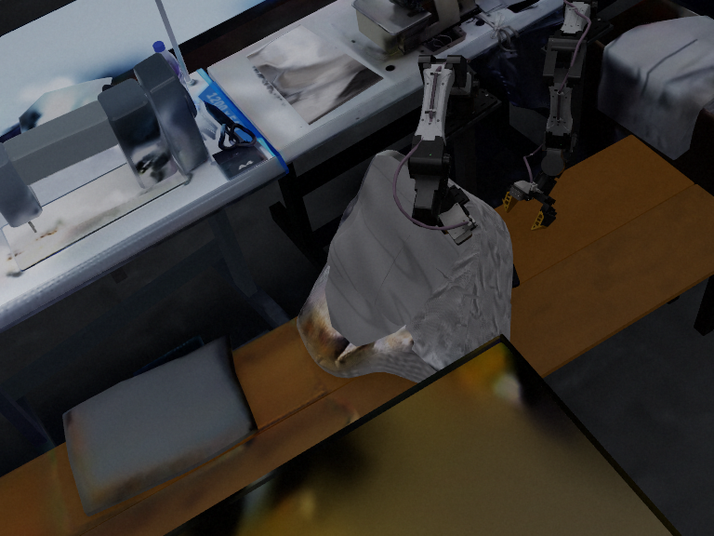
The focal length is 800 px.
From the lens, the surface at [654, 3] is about 2.70 meters away.
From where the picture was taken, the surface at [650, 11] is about 2.72 meters away.
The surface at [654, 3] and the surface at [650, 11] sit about 0.03 meters from each other.
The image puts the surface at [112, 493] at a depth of 1.93 meters.
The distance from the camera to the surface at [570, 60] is 1.98 meters.
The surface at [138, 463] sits 1.96 meters from the camera.
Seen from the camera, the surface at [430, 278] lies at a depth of 1.89 meters.
